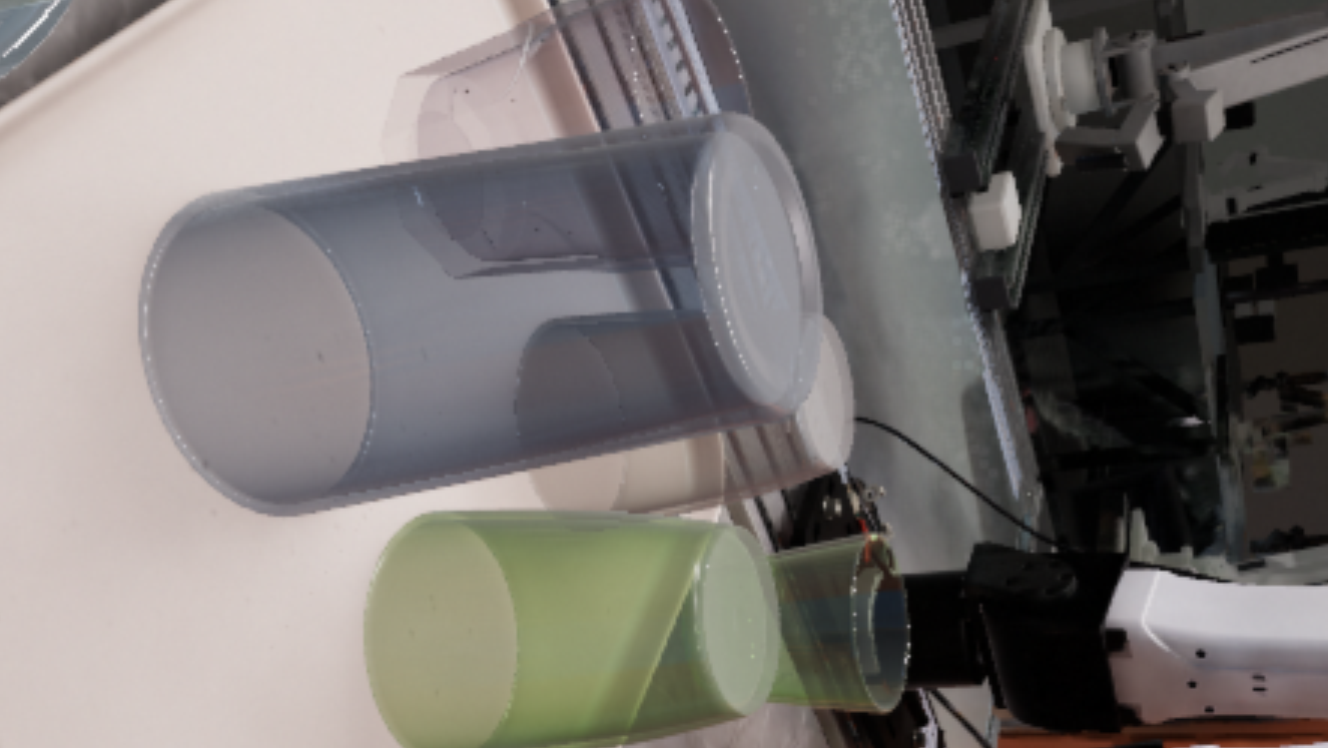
the greyish-blue glass seen at (362, 292) end-to-end length	155mm
distance from camera to the greyish-blue glass seen at (362, 292)	280mm
the greyish-blue glass seen at (362, 292) width (real)	71mm
the green glass seen at (584, 677) depth estimate	345mm
